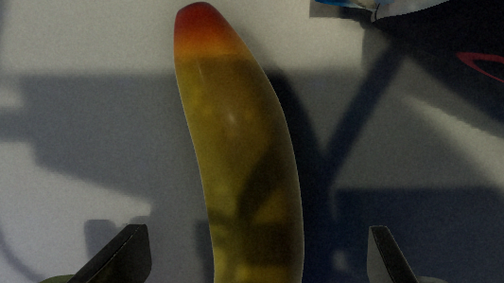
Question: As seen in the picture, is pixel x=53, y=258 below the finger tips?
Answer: Yes.

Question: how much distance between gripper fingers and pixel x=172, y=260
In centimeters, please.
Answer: Around 5.4 cm, I'd say.

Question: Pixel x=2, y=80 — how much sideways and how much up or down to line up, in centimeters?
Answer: Shift 11.0 cm left and 6.2 cm up.

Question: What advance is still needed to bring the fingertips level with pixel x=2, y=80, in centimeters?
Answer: It's 1.1 cm.

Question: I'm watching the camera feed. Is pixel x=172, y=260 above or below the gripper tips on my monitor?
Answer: In the picture, pixel x=172, y=260 is below the gripper tips.

